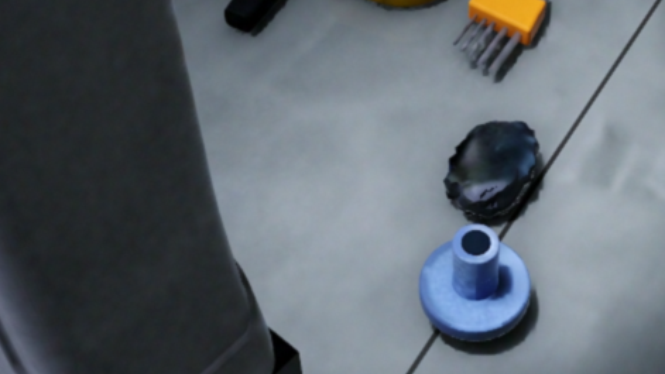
the blue flanged disc @ (482,299) grip opening: 44 millimetres.
distance from camera to the blue flanged disc @ (482,299): 484 millimetres.
